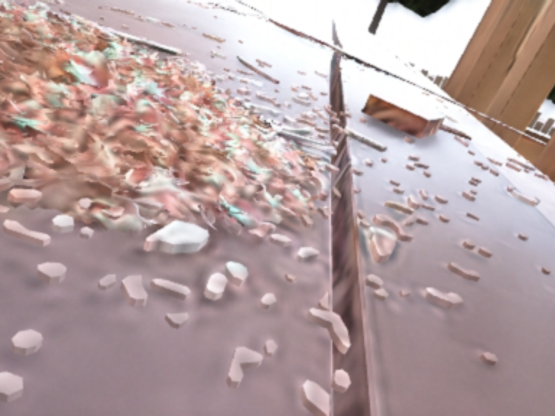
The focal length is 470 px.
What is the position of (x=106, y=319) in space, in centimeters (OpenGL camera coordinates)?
(-2.6, -1.7, -7.0)

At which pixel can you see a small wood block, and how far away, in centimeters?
(409, 117), 26.3 centimeters

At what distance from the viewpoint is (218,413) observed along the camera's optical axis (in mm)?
63

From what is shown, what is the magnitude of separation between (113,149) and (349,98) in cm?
23.7

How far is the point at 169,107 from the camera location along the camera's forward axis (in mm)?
140

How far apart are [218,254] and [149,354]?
33 mm

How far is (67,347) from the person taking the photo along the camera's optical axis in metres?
0.063

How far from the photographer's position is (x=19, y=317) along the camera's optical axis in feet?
0.209

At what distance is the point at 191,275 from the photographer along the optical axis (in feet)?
0.288

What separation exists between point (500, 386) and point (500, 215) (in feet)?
0.378

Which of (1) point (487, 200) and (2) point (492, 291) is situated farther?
(1) point (487, 200)

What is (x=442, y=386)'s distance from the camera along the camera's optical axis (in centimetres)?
8.4

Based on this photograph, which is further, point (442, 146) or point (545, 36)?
point (545, 36)

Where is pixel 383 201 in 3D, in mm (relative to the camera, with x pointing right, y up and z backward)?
(35, 2, -159)

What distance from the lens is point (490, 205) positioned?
0.199m

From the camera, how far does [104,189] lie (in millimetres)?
99

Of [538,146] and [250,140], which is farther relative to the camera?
[538,146]
